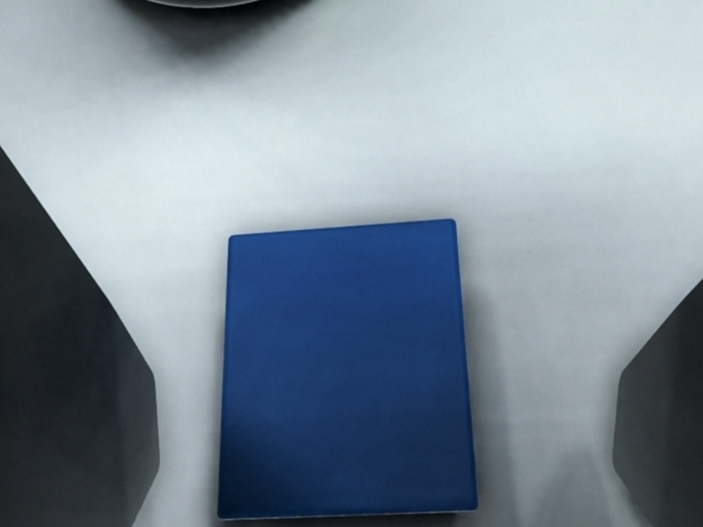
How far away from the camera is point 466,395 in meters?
0.089

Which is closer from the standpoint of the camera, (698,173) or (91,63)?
(698,173)

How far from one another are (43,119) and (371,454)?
84mm

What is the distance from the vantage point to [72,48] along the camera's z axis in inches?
5.45

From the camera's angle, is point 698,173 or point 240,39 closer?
point 698,173

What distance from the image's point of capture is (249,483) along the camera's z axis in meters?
0.088

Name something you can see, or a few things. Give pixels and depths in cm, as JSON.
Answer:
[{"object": "small blue block", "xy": [348, 407], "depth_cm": 9.0}]

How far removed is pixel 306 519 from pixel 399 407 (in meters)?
0.024

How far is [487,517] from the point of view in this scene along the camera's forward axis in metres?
0.100

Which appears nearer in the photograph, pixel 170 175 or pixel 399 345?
pixel 399 345

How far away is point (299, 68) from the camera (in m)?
0.131

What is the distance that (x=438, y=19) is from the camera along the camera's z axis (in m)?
0.131

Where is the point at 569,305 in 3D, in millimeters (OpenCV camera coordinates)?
(30, 6, 109)

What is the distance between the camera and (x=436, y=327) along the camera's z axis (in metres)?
0.093

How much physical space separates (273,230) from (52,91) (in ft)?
0.159

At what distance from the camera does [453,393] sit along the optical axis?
8.9 centimetres

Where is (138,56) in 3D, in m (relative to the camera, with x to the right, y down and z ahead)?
(-0.036, -0.035, 0.136)

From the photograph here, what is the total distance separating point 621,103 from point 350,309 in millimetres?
56
